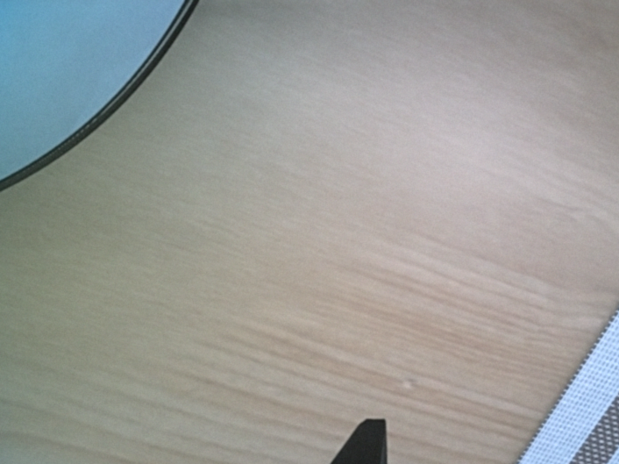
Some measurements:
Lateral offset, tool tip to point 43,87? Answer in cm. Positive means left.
7.8
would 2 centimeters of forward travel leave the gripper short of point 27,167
Yes
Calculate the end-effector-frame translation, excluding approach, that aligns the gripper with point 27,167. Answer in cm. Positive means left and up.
7.6, 2.6
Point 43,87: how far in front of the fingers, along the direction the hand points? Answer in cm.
5.3
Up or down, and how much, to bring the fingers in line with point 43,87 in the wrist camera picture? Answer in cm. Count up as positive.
3.5
